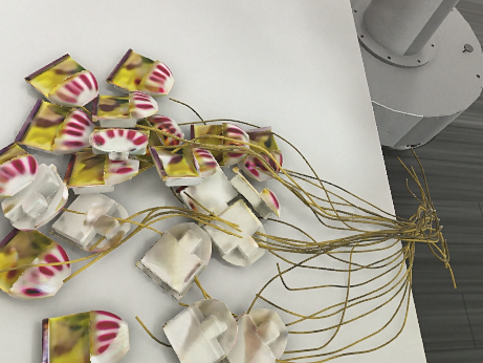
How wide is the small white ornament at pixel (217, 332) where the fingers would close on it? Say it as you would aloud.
four centimetres
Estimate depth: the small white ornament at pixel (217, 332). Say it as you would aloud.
twenty-one centimetres
